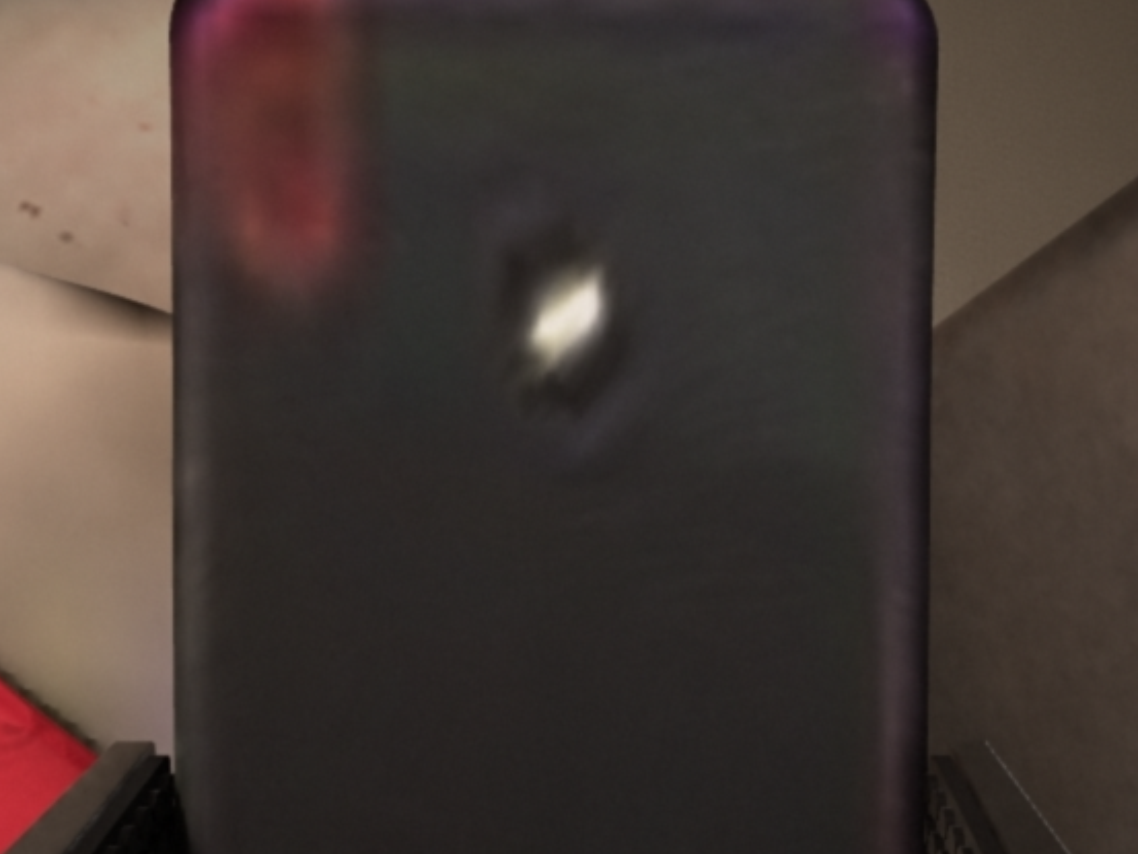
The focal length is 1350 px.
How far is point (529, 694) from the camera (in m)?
0.145
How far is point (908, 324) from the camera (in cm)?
14.4
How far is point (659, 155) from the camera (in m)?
0.142
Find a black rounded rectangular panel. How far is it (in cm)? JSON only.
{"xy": [653, 396], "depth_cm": 14.4}
